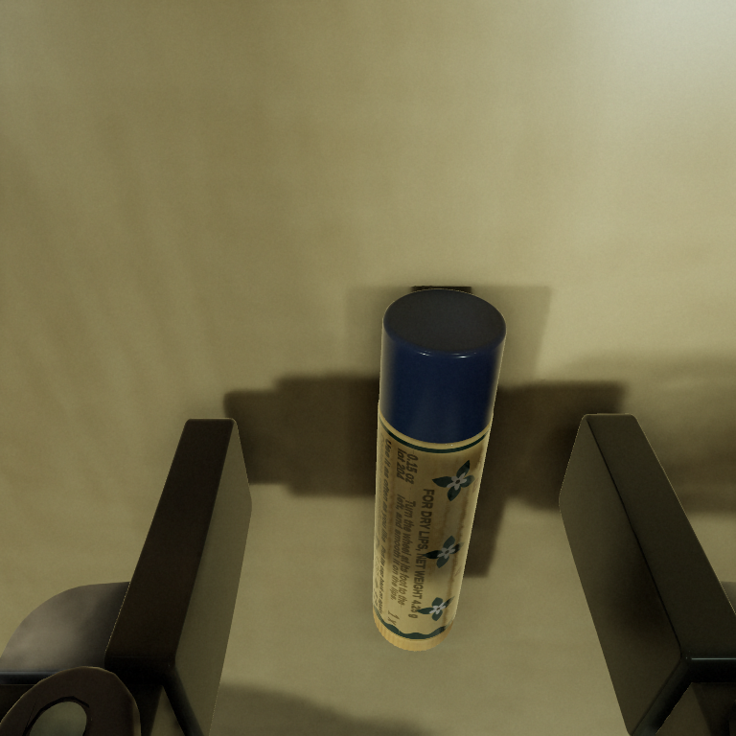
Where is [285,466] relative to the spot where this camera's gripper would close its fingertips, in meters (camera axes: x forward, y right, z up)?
(0.005, -0.021, -0.004)

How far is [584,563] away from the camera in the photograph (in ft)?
0.28

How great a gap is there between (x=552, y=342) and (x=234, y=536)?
0.05 m

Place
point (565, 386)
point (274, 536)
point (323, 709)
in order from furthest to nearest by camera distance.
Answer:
point (323, 709), point (274, 536), point (565, 386)

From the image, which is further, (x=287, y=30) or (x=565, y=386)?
(x=565, y=386)

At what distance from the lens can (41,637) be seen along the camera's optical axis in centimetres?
6.2

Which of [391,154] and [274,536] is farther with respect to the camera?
[274,536]

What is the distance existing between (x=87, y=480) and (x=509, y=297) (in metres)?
0.08

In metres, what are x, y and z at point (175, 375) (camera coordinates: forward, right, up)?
(0.090, -0.029, -0.001)

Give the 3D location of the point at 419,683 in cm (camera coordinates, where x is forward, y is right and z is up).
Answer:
(15.0, 1.3, -8.0)

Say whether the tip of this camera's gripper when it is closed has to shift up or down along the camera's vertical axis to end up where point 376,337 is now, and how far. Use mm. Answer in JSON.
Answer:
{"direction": "up", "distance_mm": 17}

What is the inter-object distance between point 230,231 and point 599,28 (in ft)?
0.16

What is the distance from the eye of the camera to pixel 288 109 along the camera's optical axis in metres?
0.07

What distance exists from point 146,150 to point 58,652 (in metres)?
0.06

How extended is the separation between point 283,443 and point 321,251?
0.04 m

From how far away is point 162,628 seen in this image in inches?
2.38

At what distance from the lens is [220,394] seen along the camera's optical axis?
0.09 metres

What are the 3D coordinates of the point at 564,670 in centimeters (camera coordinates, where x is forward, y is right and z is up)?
(14.6, 4.9, -7.5)

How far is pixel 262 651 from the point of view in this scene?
140 mm

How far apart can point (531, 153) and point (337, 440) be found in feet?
0.17

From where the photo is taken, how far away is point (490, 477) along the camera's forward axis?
0.10 meters

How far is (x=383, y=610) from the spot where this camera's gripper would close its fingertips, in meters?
0.03

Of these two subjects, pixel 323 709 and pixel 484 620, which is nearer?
pixel 484 620

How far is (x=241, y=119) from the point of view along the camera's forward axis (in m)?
0.07

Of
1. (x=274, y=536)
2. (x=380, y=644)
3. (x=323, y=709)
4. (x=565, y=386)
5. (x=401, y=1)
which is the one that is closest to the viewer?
(x=401, y=1)

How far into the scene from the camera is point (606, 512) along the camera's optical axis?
0.259 ft

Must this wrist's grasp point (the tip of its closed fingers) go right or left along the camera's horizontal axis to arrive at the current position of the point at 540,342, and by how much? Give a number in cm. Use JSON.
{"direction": "right", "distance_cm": 1.9}
